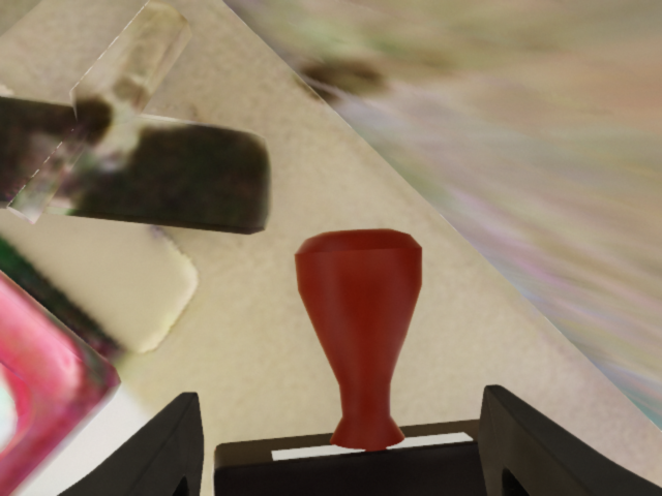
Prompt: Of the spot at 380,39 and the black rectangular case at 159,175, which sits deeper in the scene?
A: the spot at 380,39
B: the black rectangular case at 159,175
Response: B

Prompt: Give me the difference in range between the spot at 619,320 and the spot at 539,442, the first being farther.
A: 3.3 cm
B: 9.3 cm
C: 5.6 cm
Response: C

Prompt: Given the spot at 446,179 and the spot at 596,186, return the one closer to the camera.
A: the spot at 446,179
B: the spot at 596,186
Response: B

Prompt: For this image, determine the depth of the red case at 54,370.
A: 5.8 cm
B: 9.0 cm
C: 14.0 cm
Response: C

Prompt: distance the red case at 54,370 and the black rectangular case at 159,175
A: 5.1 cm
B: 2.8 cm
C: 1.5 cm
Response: A

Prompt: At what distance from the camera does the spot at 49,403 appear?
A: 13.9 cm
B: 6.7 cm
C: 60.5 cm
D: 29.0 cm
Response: A

